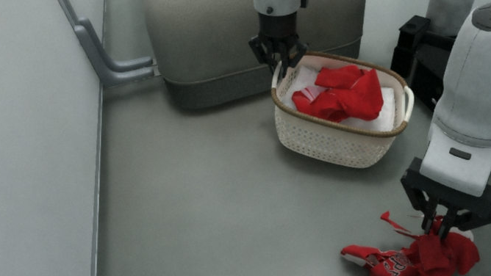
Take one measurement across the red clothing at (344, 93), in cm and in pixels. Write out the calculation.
True size ≈ 19.3 cm
Endpoints: (291, 97), (381, 91)
Apparent size = √((381 - 291)² + (97 - 91)²) = 90 px
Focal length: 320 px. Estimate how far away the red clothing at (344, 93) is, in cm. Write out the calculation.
Depth = focal length · true size / apparent size = 320 · 19.3 / 90 = 68.6 cm
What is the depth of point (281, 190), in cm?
71.3
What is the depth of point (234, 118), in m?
0.892
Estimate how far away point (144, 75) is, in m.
0.952
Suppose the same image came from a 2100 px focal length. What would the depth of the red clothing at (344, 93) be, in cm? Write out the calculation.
Depth = focal length · true size / apparent size = 2100 · 19.3 / 90 = 450.3 cm
